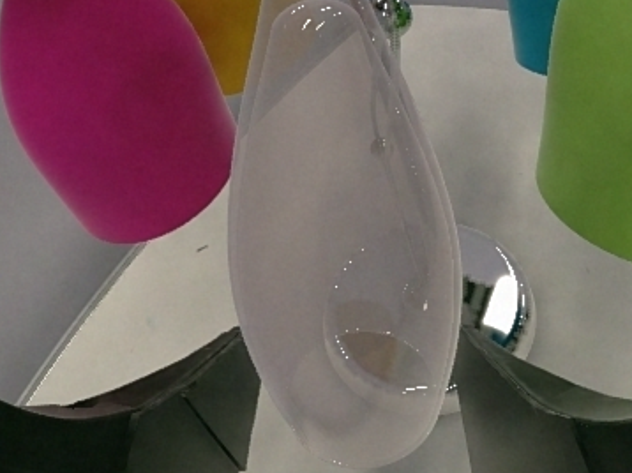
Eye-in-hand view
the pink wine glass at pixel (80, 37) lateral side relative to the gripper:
left
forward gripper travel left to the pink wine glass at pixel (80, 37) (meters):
0.03
